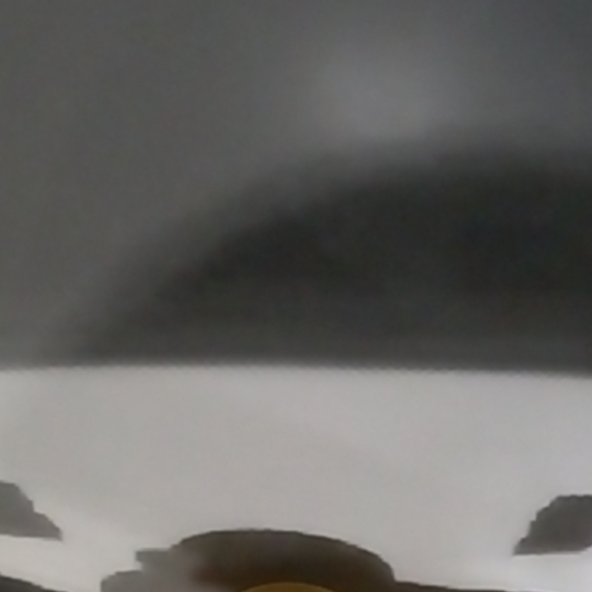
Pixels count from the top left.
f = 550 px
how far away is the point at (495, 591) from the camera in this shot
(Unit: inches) The point at (495, 591) sits about 4 inches away.
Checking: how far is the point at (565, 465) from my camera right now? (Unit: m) Around 0.06 meters.
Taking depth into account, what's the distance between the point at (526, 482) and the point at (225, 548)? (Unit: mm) Approximately 49 millimeters.
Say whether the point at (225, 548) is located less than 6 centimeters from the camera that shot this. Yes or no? No.
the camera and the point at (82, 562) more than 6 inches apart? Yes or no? No.
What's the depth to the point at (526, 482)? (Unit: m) Roughly 0.07 meters from the viewpoint.
